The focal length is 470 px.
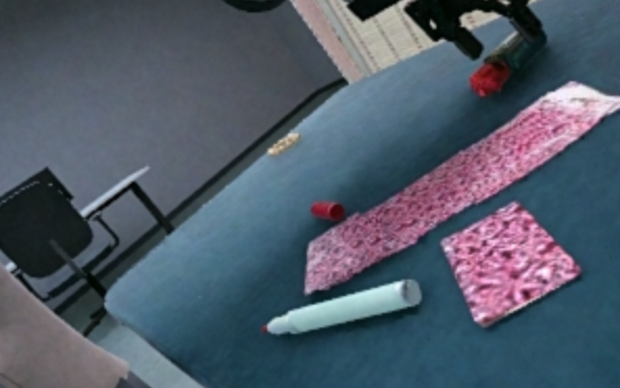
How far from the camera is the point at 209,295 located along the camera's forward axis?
526 millimetres

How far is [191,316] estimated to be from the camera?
51.0 centimetres

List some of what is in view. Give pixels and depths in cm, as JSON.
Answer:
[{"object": "white marker", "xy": [299, 320], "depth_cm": 33.6}, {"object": "pink card", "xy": [506, 263], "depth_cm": 26.1}, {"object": "pink speckled strip", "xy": [470, 170], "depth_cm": 37.4}, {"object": "dark ink bottle", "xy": [510, 51], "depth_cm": 46.8}]

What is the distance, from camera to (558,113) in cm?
35.7

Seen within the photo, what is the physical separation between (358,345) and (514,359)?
10.2 cm

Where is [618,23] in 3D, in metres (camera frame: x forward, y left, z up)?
(0.425, -0.309, 0.170)

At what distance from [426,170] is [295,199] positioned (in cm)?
22.6

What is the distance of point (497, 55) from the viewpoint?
476 millimetres

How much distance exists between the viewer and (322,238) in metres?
0.438

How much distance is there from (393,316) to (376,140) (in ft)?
1.137

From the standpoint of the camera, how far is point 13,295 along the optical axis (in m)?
0.392

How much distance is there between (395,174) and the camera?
18.64 inches

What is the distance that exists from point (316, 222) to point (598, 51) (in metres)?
0.322

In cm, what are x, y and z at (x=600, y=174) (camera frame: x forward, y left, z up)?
(27.2, -17.6, 1.3)

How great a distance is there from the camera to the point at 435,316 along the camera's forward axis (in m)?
0.270
